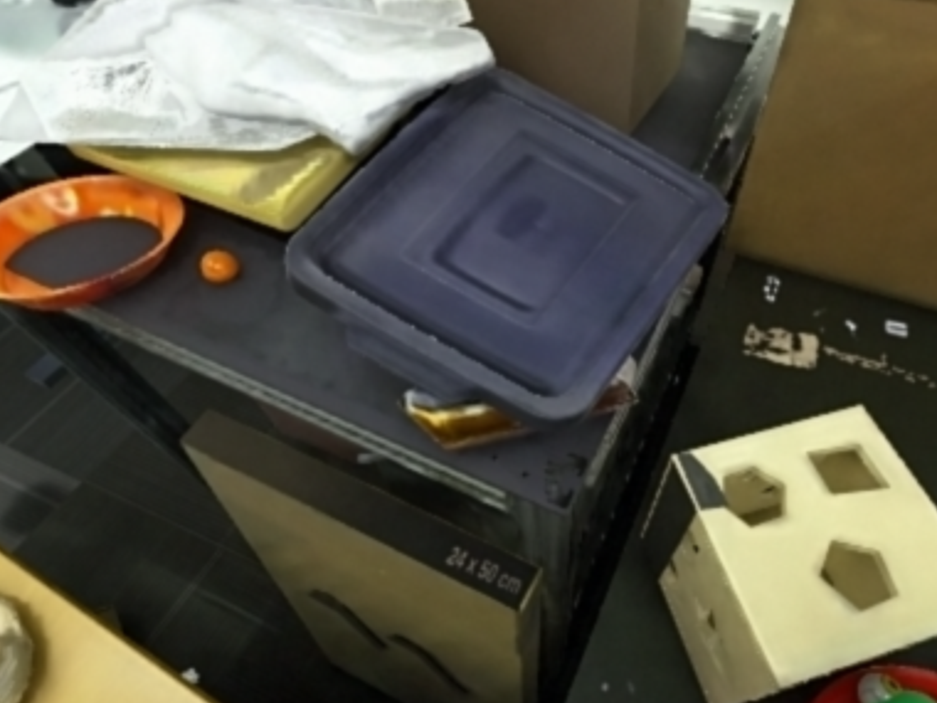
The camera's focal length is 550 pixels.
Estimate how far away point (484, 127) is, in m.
0.529
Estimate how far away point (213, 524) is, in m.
1.262
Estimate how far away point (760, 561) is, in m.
0.315
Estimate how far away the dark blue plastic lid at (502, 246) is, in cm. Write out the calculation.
True size: about 26.9 cm
Edges: (375, 155), (638, 343)
Apparent size = sqrt((638 - 375)^2 + (343 - 155)^2) = 323 px
Depth = focal length * true size / apparent size = 550 * 26.9 / 323 = 45.8 cm
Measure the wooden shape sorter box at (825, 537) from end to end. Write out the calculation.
True size: about 18.3 cm
Edges: (666, 596), (929, 500)
Apparent size = sqrt((929 - 666)^2 + (596 - 500)^2) = 280 px
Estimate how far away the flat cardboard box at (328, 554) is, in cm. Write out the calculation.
True size: about 45.3 cm
Edges: (210, 487), (537, 672)
Apparent size = sqrt((537 - 210)^2 + (672 - 487)^2) = 376 px
Depth = focal length * true size / apparent size = 550 * 45.3 / 376 = 66.3 cm
